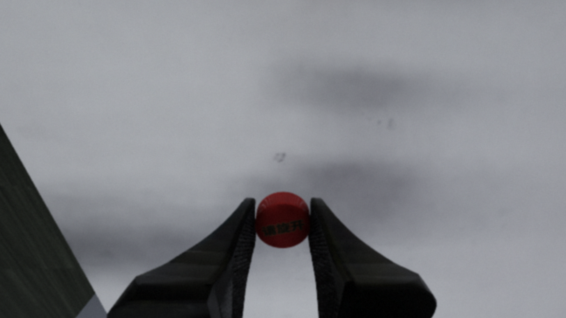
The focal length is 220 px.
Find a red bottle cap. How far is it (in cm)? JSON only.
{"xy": [278, 229], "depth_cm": 11.4}
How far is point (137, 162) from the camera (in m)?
0.163
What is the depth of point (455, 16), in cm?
13.3
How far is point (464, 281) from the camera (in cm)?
25.2
